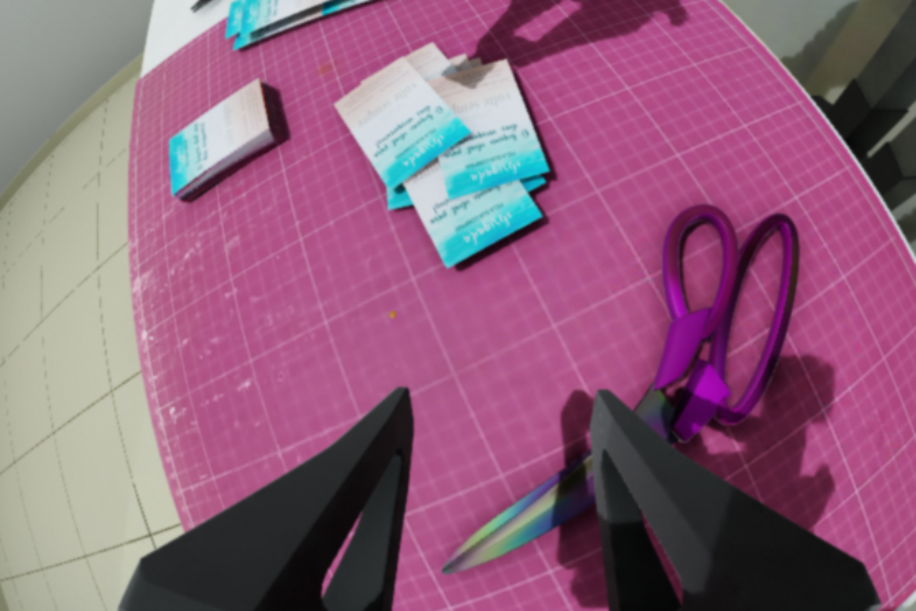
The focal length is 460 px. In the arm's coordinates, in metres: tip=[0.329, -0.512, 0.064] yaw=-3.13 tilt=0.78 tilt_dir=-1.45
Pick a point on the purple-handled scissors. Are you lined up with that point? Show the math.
Purple-handled scissors: pixel (710, 388)
Spot straight below the gripper: (522, 408)
Error right in the image: about 0.082 m
Error up in the image: about 0.006 m
Image right, in the arm's axes = (cos(yaw), sin(yaw)) = (cos(-3.13), sin(-3.13)) = (-1.000, -0.012)
Image up, in the arm's axes = (-sin(yaw), cos(yaw)) = (0.012, -1.000)
Move = error right * image right + error up * image up = 0.082 * (-1.000, -0.012) + 0.006 * (0.012, -1.000) = (-0.082, -0.007) m
New position = tip + move = (0.329, -0.512) + (-0.082, -0.007) = (0.247, -0.519) m
Distance to move = sqrt((-0.082)^2 + (-0.007)^2) = 0.082 m
Lined up (within 0.02 m)? 0.082 >= 0.02, so no
